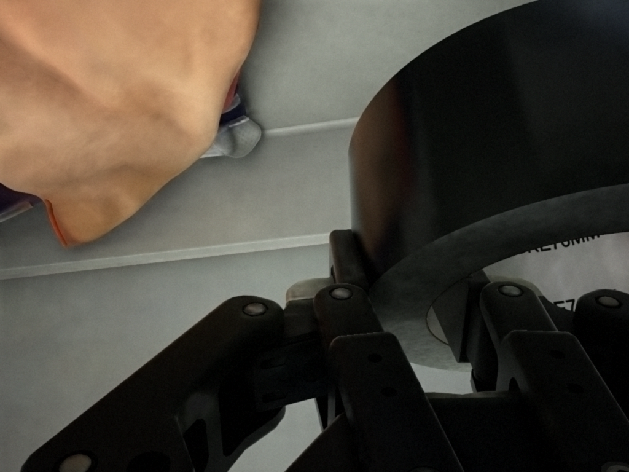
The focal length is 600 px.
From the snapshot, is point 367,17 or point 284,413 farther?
point 367,17

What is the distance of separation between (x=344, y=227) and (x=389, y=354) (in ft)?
1.03

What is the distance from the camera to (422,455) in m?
0.08

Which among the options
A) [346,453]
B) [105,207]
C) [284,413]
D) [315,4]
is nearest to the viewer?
[346,453]

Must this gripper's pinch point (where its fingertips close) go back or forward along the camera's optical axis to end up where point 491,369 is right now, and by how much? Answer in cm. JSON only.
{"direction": "back", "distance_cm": 4.3}

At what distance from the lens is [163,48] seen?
30.1 centimetres

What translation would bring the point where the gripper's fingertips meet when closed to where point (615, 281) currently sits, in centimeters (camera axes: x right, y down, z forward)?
(7.2, 0.7, 1.3)

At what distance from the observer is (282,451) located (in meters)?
0.35

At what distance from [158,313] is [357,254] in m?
0.29

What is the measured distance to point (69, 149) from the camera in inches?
13.62

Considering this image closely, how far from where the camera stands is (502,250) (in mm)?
125

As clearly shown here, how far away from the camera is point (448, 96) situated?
0.432 ft

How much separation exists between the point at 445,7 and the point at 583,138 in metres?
0.29

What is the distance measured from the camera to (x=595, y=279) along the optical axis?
19.1 centimetres

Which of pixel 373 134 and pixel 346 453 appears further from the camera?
pixel 373 134

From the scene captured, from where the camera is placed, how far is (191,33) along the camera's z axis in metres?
0.30

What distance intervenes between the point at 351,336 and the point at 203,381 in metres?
0.03

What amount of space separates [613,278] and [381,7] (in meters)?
0.25

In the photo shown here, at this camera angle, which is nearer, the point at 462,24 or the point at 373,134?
the point at 373,134

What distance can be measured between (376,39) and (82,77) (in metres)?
0.19

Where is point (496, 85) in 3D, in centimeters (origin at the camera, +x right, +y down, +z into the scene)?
(3.8, -3.1, 12.5)

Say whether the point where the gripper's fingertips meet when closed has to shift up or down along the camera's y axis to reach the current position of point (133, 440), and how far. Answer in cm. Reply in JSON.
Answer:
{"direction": "down", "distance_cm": 2.2}

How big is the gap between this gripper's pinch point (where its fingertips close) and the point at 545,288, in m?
0.06

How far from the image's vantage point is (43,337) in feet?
1.37

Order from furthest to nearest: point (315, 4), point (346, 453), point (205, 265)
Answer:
point (205, 265), point (315, 4), point (346, 453)

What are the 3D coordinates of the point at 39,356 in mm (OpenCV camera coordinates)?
(-190, 83, 411)

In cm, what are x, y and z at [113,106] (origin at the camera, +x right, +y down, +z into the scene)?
(-11.2, -7.2, 33.1)
